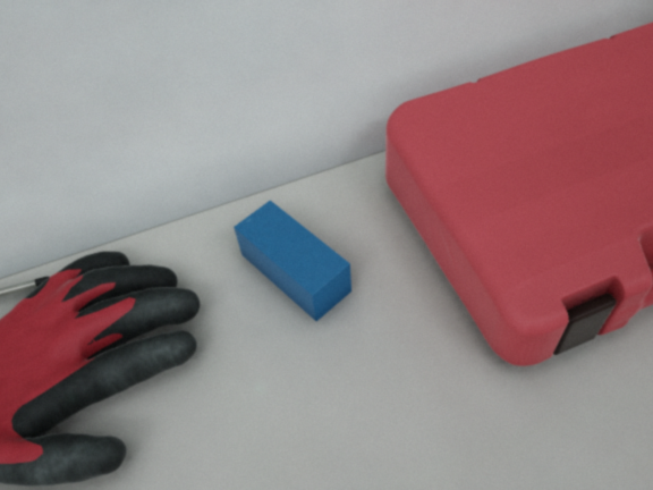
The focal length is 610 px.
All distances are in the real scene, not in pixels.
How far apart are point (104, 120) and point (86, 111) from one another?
1.3cm

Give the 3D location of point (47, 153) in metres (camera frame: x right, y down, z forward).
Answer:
(-0.187, -0.061, 0.403)

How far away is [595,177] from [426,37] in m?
0.160

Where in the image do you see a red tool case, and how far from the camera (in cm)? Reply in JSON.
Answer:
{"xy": [630, 127], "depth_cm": 42.3}

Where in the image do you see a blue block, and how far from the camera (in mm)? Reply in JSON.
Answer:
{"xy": [291, 251], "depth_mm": 418}

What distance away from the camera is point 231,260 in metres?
0.461

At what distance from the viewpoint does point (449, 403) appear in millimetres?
383

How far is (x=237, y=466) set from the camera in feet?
1.202

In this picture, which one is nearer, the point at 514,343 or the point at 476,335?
the point at 514,343

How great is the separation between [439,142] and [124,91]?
0.702 ft

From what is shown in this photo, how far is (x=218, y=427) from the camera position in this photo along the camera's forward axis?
0.382 metres

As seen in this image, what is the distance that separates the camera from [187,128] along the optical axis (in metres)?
0.431

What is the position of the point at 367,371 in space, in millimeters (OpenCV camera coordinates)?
(27, 83, 399)

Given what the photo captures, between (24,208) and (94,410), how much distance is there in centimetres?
15.2

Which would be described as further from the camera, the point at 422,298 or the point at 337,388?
the point at 422,298

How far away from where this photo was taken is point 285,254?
417 millimetres

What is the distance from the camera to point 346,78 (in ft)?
1.486

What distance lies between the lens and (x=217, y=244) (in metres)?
0.471

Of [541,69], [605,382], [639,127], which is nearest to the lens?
[605,382]
